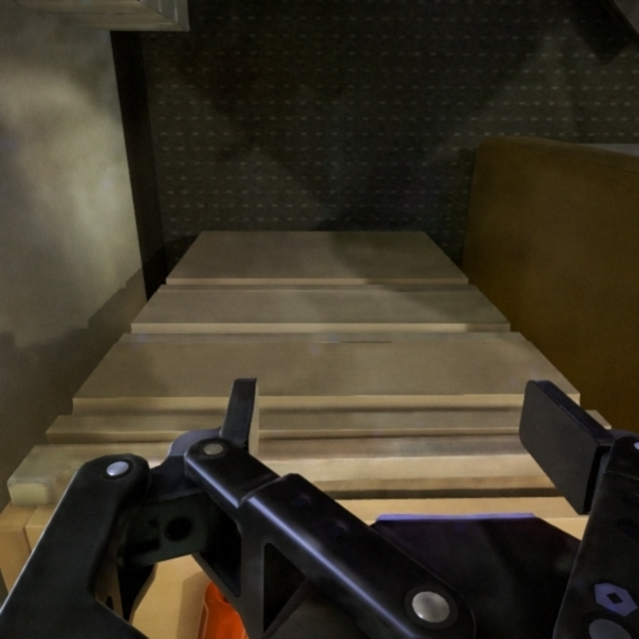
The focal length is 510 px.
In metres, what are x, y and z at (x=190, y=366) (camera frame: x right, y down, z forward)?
(-0.107, 0.039, 0.422)

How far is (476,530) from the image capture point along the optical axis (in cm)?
9.1

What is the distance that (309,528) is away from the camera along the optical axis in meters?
0.080

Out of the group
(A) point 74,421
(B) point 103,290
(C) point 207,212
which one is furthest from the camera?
(C) point 207,212

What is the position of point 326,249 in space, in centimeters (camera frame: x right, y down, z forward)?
(1.1, -10.7, 77.3)

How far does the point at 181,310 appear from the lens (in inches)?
21.34

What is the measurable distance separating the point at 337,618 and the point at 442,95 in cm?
94.1

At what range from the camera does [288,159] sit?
91.5cm

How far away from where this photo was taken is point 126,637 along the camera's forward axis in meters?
0.066

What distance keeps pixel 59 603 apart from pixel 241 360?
0.363 m

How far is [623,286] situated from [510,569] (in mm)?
455

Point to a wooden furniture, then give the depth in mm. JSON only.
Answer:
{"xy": [319, 262], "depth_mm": 710}

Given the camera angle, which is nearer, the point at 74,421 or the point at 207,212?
the point at 74,421

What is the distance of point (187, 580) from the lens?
310 millimetres

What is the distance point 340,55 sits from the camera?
853 millimetres

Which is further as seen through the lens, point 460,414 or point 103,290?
point 103,290

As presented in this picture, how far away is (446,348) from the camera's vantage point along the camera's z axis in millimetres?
458

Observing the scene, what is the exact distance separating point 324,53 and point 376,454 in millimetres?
750
